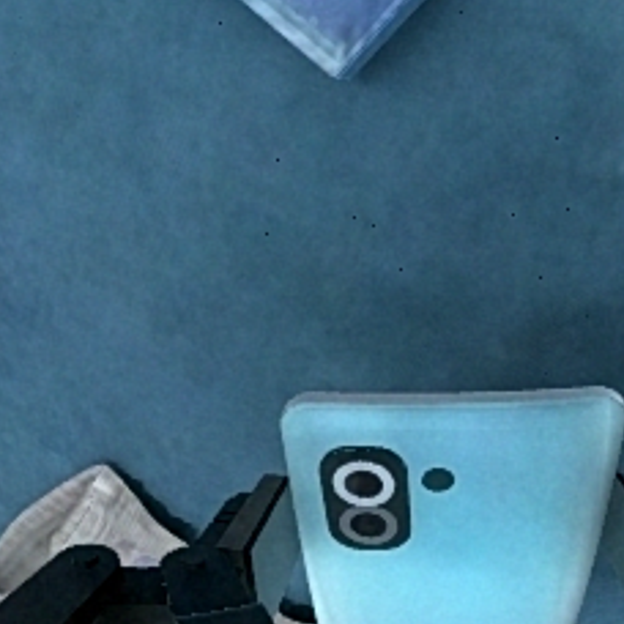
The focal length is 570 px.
the light blue smartphone at 463,562 camera distance: 13 cm.
the spot at 261,592 distance from lens: 10 cm.
d(the light blue smartphone at 463,562, the spot at 242,250): 13 cm.
d(the spot at 255,91, the spot at 261,592): 15 cm.
camera depth of the spot at 192,515: 28 cm.
the spot at 255,91 distance from viewpoint: 19 cm.
